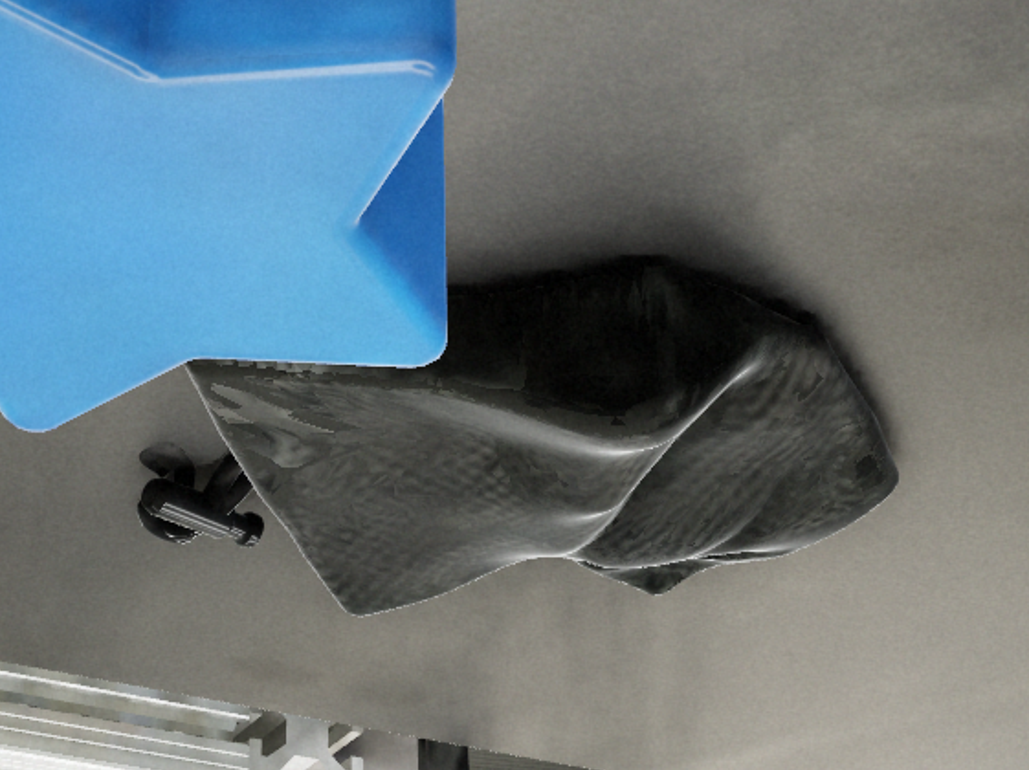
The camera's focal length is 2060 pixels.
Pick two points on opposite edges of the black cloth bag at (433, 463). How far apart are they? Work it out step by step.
Actual size ≈ 15.1 cm
Edge pixels: (137, 510), (863, 397)
Size in pixels = sqrt((863 - 137)^2 + (510 - 397)^2) = 735 px
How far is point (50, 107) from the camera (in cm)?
10.1
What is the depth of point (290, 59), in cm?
9.9
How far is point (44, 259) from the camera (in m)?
0.113
